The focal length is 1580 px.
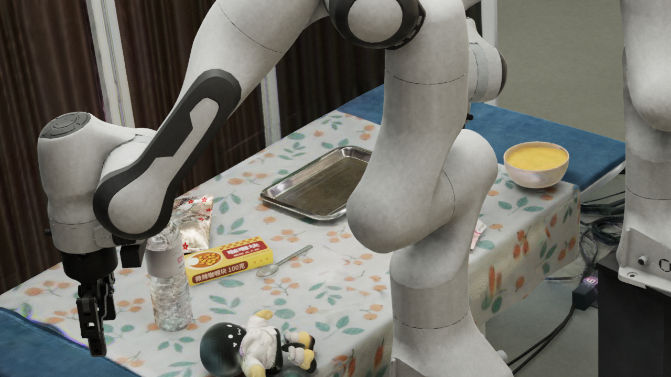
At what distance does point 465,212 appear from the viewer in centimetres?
217.1

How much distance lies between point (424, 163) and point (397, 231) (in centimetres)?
9.5

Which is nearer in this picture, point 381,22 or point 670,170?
point 381,22

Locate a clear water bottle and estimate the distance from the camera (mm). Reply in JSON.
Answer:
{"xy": [163, 277], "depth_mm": 2470}

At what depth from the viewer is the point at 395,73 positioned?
2.035 metres

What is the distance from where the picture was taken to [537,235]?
2.765m

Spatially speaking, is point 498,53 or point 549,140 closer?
point 498,53

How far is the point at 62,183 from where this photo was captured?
2.063 meters

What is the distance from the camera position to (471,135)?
2.197 meters

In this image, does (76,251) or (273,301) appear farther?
(273,301)

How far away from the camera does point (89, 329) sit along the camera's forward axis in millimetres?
2146

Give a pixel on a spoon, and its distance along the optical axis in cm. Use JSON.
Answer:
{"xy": [269, 268], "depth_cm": 267.3}

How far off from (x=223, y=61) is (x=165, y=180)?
16.7 centimetres

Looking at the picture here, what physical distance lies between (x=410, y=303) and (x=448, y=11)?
44.0 cm

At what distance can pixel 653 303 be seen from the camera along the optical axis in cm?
254.2

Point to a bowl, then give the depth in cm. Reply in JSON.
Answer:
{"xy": [541, 156], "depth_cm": 286.0}

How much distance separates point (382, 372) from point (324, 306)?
0.143 m

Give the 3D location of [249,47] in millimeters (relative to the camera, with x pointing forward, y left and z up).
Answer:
(1964, 106, 175)

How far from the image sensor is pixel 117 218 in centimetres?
199.1

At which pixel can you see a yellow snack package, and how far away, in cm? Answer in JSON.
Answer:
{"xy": [250, 254], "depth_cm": 267.8}

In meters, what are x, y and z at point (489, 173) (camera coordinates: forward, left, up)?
(2.188, -0.213, 0.021)
